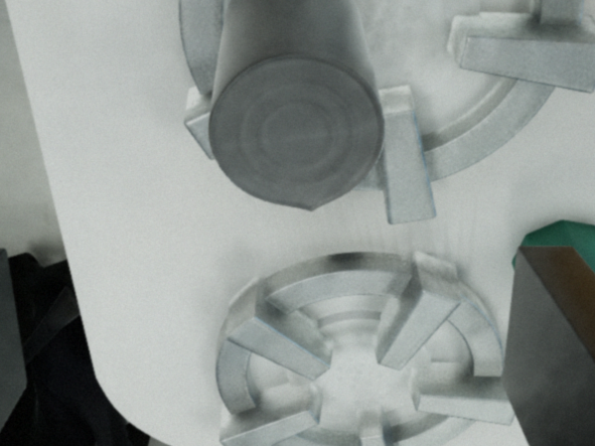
the grey cylinder near (x=316, y=125) depth (from camera): 191 millimeters
the grey burner grate near (x=313, y=382) to the grey cylinder near (x=316, y=125) straight line: 200 millimeters
spatial distance pixel (x=477, y=87) to pixel (x=258, y=273): 120 millimeters
larger camera distance the grey burner grate near (x=313, y=382) or pixel (x=43, y=299): pixel (x=43, y=299)
